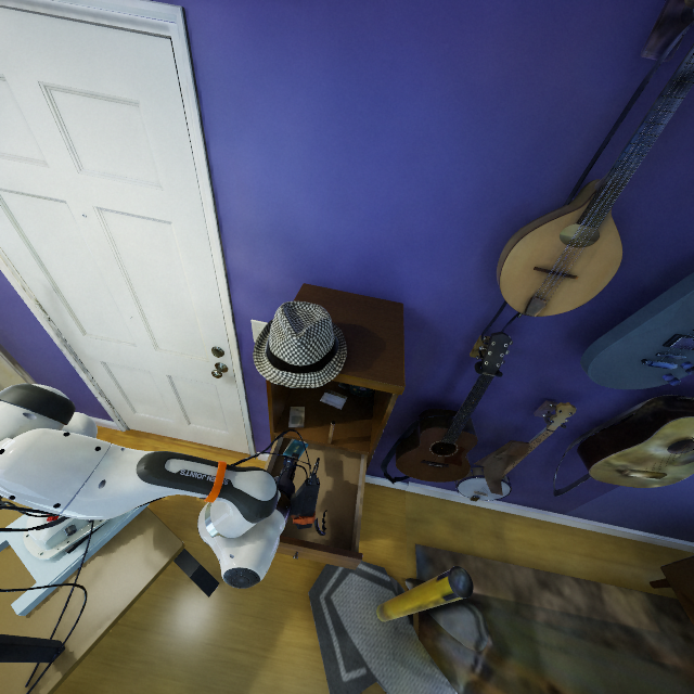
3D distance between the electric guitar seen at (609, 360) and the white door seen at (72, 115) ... 69.2in
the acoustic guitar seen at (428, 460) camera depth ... 52.4in
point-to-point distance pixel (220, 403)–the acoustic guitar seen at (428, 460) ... 47.4in
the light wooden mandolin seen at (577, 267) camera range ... 28.1in
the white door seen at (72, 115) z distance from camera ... 30.7in
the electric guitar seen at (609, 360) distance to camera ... 33.2in
